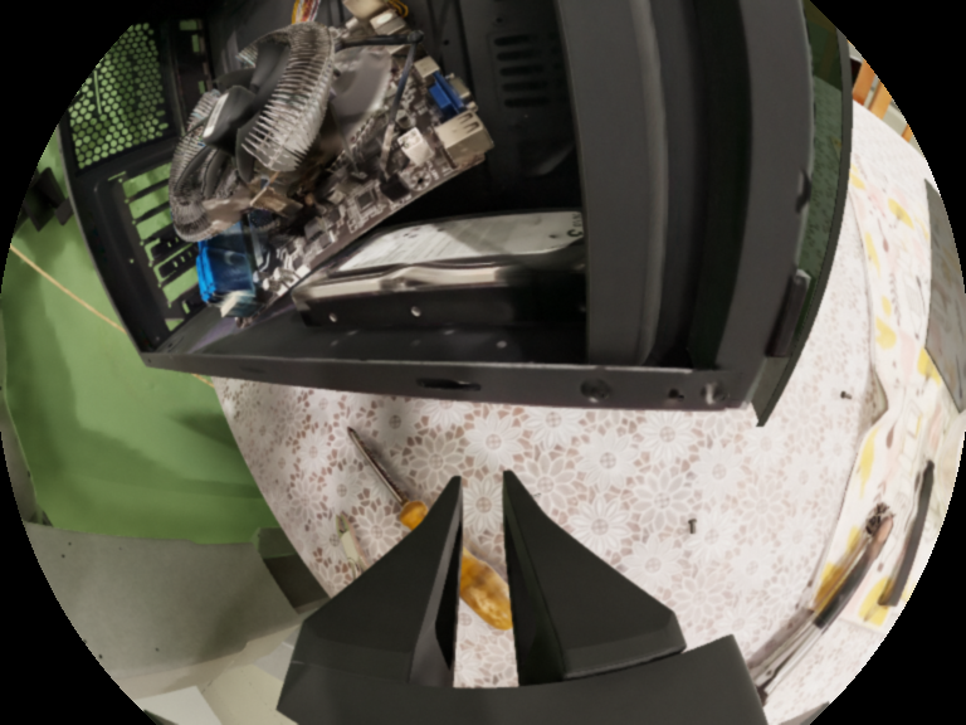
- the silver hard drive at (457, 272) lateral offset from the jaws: Left: 8 millimeters
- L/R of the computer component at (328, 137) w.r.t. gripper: Left
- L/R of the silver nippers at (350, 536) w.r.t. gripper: Left
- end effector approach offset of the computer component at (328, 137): 96 millimeters
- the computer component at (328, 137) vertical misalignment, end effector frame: Up: 138 millimeters
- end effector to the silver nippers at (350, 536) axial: 47 millimeters
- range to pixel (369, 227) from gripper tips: 125 millimeters
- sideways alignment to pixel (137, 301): Left: 288 millimeters
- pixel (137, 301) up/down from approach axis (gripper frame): Up: 61 millimeters
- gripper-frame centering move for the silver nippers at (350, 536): Left: 88 millimeters and down: 101 millimeters
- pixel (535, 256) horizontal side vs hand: Right
